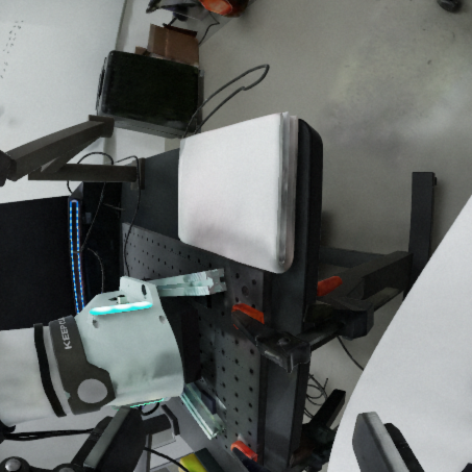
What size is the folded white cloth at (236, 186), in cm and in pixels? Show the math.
Real size ≈ 12.5 cm
Edge pixels: (234, 260), (239, 123)
Apparent size = sqrt((239 - 234)^2 + (260 - 123)^2) = 137 px
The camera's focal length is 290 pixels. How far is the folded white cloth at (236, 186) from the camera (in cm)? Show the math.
Depth = focal length * real size / apparent size = 290 * 12.5 / 137 = 26.5 cm
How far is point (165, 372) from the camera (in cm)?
28.6
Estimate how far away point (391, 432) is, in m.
0.075
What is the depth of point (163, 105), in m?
1.602
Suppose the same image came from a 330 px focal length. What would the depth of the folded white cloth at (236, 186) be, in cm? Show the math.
Depth = focal length * real size / apparent size = 330 * 12.5 / 137 = 30.1 cm
